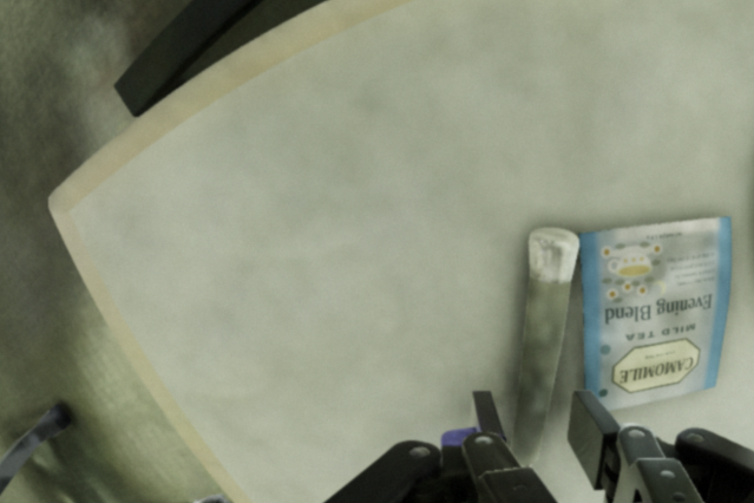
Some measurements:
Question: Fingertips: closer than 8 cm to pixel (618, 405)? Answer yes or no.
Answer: yes

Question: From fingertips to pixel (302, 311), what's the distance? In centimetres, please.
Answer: Pixel (302, 311) is 9 cm away.

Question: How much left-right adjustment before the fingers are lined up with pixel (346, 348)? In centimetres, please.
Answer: 7 cm left.

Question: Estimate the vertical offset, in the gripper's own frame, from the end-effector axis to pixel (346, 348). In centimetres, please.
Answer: Go 2 cm up.

